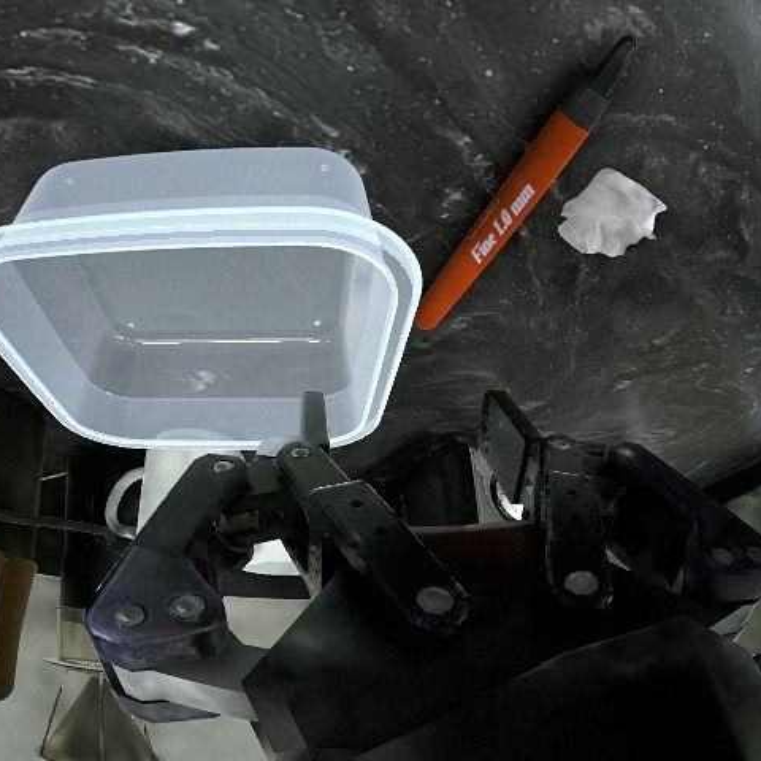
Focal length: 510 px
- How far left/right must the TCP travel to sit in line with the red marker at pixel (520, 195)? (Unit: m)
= 0.045 to the right
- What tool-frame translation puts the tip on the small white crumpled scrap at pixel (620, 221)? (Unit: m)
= 0.095 to the right, then 0.069 up, then 0.030 forward
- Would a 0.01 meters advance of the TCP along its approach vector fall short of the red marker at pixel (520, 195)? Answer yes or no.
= yes
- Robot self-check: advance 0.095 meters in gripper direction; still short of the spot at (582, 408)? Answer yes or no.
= yes
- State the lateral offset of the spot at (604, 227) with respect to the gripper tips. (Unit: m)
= 0.090 to the right
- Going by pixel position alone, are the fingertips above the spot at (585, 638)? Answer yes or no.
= yes
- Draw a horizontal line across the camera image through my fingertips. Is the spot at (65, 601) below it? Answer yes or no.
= yes
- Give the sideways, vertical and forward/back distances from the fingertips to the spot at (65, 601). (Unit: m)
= 0.226 to the left, then 0.224 down, then 0.109 forward
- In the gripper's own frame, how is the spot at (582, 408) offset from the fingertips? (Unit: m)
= 0.177 to the right, then 0.077 down, then 0.158 forward
